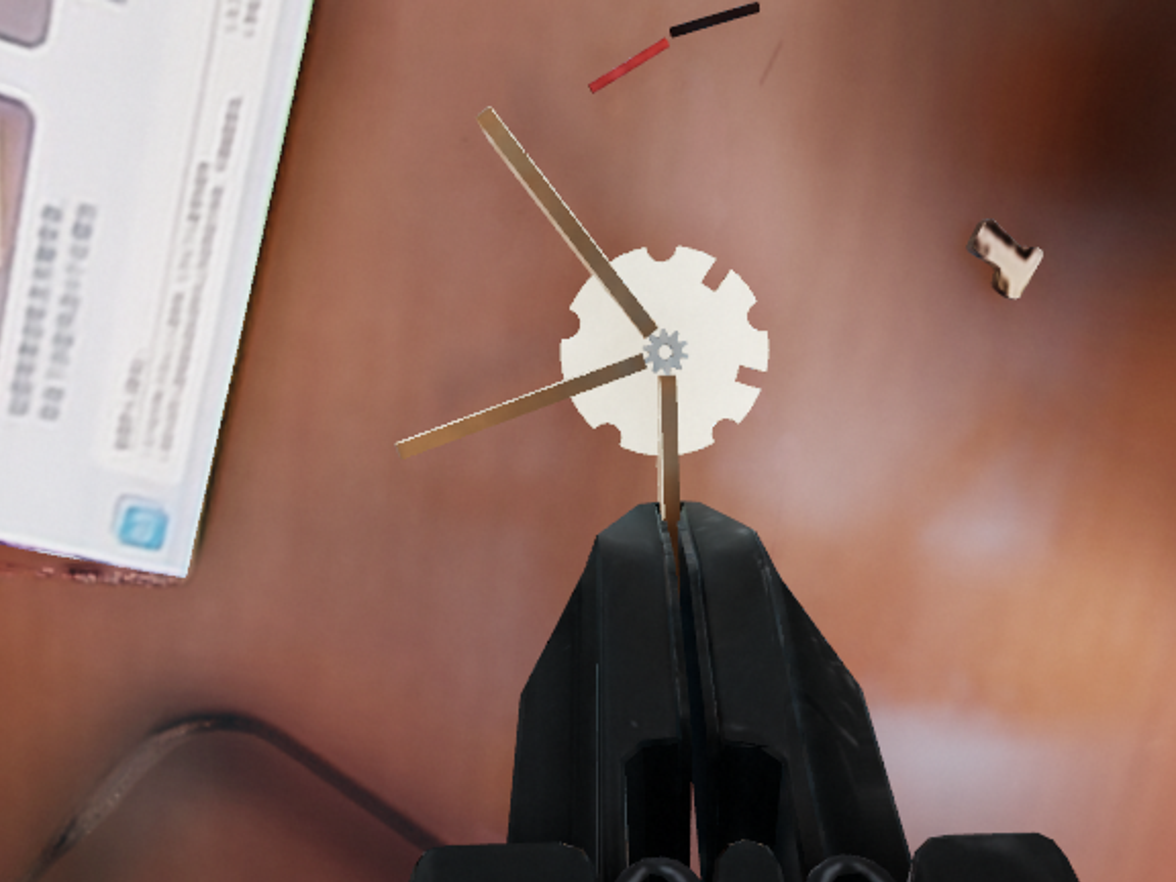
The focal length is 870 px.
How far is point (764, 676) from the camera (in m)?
0.079
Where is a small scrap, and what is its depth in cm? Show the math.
Position in the image: (997, 254)
Endpoints: (969, 240), (1031, 278)
Size in the image = sqrt((1031 - 969)**2 + (278 - 240)**2) = 73 px
Actual size ~ 1.1 cm
Distance = focal length * actual size / size in the image = 870 * 1.1 / 73 = 13.1 cm
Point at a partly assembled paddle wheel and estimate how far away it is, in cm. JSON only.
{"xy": [633, 380], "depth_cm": 12.0}
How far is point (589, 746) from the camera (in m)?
0.080
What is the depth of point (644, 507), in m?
0.120
